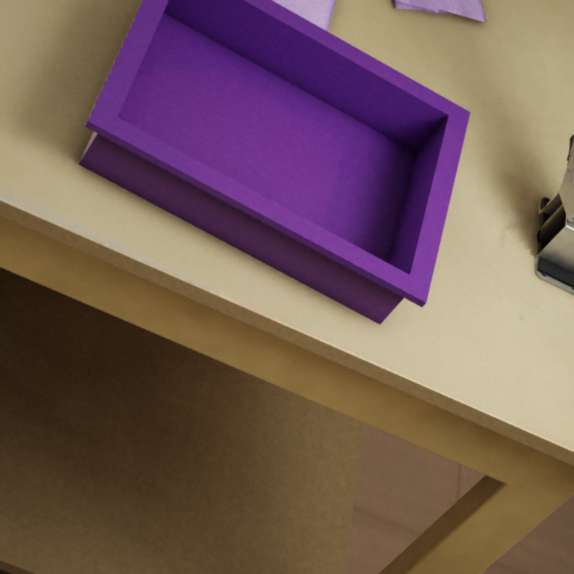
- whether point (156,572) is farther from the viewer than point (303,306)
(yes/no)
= Yes
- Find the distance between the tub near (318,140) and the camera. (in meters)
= 1.82
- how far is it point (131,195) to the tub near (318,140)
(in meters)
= 0.24
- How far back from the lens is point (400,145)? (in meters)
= 1.87
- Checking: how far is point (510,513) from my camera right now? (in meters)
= 1.86
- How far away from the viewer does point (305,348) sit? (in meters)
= 1.68
